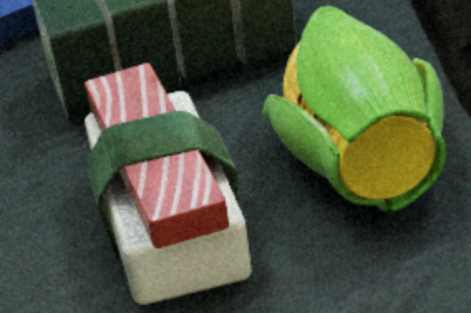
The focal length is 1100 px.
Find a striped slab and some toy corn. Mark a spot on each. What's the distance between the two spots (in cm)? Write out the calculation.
Striped slab: at (196, 201), depth ≈ 30.0 cm
Toy corn: at (347, 55), depth ≈ 32.4 cm
Offset across the image ≈ 6.3 cm
Depth offset = 32.4 - 30.0 = 2.4 cm
Straight-line distance = √(offset across the image² + depth offset²) = √(6.3² + 2.4²) = 6.7 cm
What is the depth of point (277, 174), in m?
0.358
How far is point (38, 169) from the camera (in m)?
0.383
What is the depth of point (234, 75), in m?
0.405
